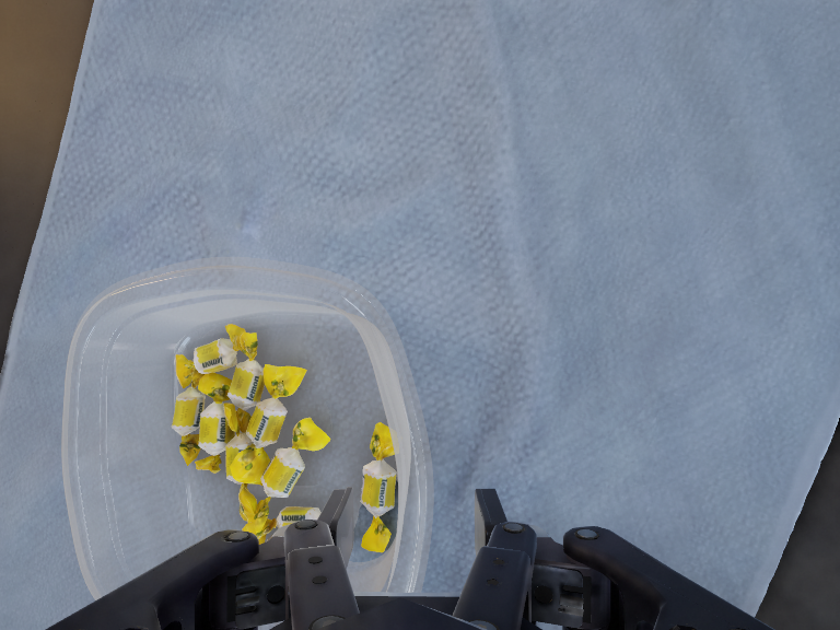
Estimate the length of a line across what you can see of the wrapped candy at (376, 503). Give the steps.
True size ≈ 6.2 cm
Edge pixels: (372, 551), (384, 424)
Apparent size = √((384 − 372)² + (551 − 424)²) = 128 px
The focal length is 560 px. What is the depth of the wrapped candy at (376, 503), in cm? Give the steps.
Distance = focal length × true size / apparent size = 560 × 6.2 / 128 = 27.1 cm
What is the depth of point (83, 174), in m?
0.321
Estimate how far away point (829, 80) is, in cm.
21.8
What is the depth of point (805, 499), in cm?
23.1
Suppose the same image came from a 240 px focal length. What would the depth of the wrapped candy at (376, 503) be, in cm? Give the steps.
Distance = focal length × true size / apparent size = 240 × 6.2 / 128 = 11.6 cm
